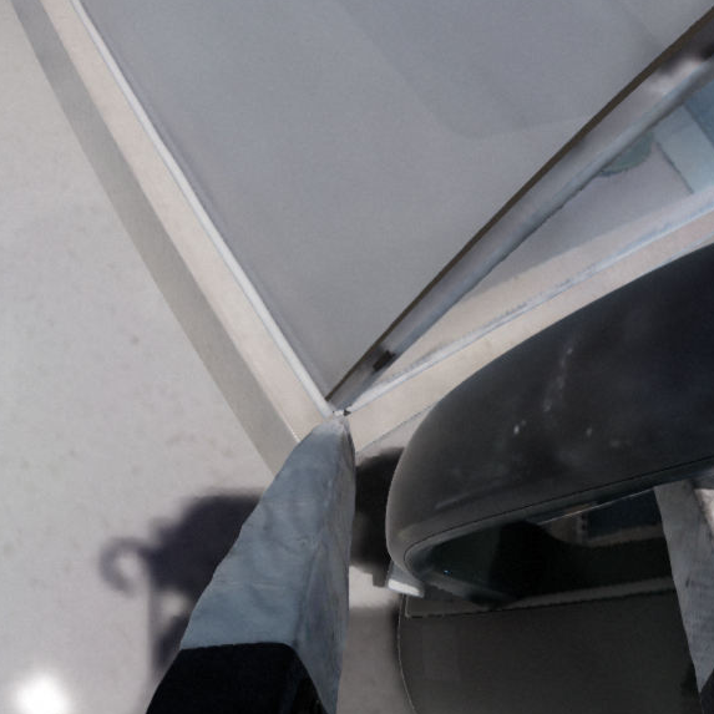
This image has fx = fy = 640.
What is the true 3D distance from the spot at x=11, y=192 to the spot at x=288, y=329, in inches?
~5.9in
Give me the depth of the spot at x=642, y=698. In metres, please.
Its depth is about 0.116m.
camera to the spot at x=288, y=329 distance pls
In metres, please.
It's roughly 0.219m from the lens.
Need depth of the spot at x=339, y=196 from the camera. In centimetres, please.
The depth is 16.5cm.
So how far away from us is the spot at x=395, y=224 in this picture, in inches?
It's 6.0in away.
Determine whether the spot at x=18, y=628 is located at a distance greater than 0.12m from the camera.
yes
